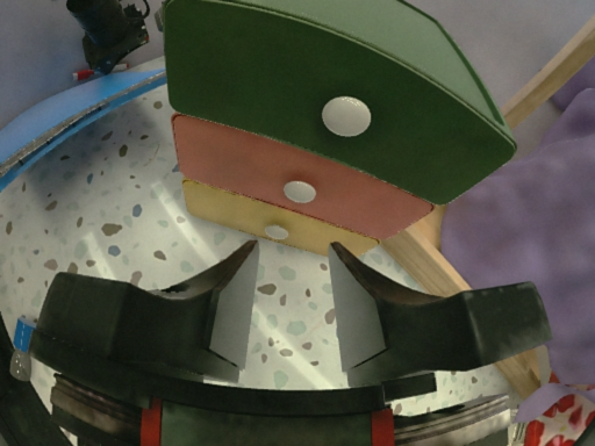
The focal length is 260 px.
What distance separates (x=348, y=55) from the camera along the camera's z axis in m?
0.085

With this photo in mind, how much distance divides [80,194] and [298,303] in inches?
11.25

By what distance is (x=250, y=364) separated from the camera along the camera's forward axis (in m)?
0.219

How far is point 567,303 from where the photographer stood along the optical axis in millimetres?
173

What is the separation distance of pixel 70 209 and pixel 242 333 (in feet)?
0.895

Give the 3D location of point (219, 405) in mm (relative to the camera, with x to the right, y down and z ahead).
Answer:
(-9, 21, 23)

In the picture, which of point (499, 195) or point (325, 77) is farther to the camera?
point (499, 195)

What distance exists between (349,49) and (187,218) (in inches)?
9.16

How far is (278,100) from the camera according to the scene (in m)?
0.112

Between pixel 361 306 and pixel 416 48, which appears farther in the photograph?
pixel 416 48

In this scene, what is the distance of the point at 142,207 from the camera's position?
0.811 feet

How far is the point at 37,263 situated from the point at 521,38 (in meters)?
0.726

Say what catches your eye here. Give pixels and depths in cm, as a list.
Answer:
- blue folder (59, 117): 12.4 cm

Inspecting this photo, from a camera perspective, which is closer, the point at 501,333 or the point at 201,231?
the point at 501,333

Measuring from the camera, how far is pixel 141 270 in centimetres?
22.2

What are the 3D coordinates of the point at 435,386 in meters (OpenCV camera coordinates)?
(0.045, 0.053, 0.063)

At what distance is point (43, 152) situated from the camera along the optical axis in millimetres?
115

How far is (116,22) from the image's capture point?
192 mm
